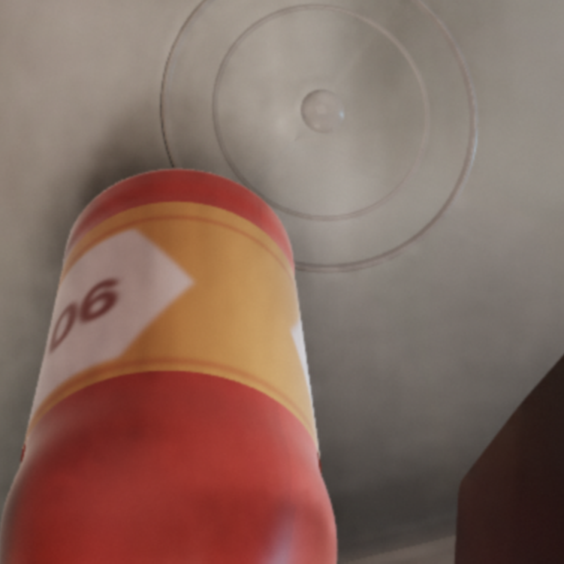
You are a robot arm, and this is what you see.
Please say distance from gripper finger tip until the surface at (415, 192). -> 0.088 m
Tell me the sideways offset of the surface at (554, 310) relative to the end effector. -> right: 0.066 m
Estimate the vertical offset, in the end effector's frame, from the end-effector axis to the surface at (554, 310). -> up: 0.007 m
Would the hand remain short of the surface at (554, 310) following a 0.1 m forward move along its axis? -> no
